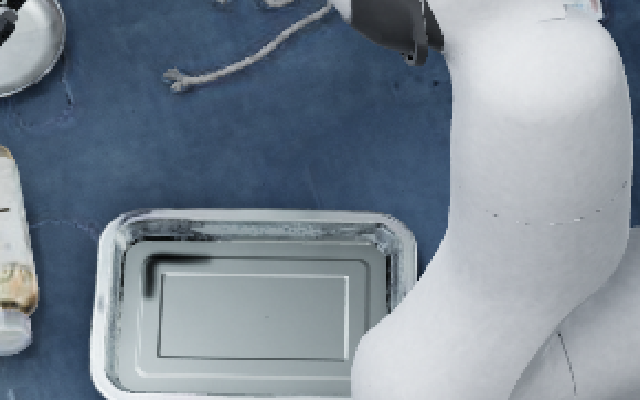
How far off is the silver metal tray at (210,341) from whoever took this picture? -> The z-distance from the camera to the silver metal tray at (210,341) is 2.29 m.
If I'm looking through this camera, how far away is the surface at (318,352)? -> The surface at (318,352) lies at roughly 2.29 m from the camera.
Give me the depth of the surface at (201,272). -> The camera depth at the surface at (201,272) is 2.33 m.
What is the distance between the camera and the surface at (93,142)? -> Along the camera's viewing axis, the surface at (93,142) is 2.40 m out.
